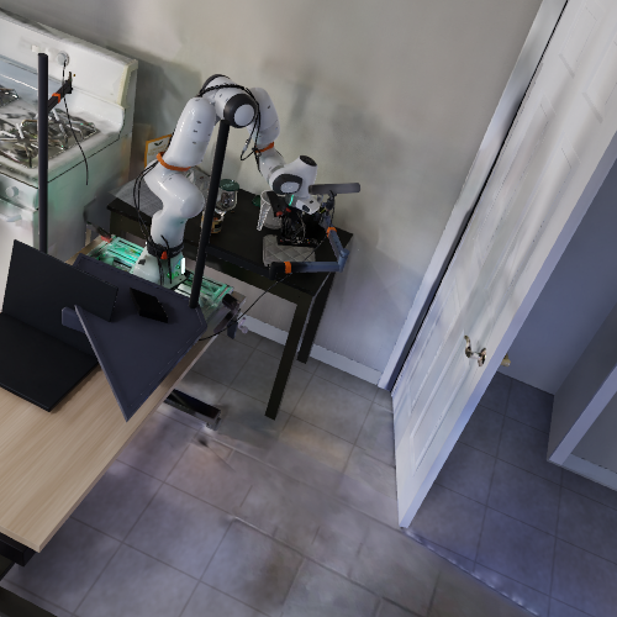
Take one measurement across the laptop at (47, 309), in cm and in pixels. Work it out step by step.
Physical span: about 40.6 cm
Opposite edges: (6, 389), (70, 265)
Apparent span = sqrt((70 - 6)^2 + (389 - 265)^2) = 140 px
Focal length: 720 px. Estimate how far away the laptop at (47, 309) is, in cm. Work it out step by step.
Depth = focal length * physical span / apparent span = 720 * 40.6 / 140 = 208.8 cm
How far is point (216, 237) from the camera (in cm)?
283.6
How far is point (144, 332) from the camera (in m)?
2.147
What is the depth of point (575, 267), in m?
3.347
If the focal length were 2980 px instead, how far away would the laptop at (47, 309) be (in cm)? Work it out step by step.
Depth = focal length * physical span / apparent span = 2980 * 40.6 / 140 = 864.2 cm
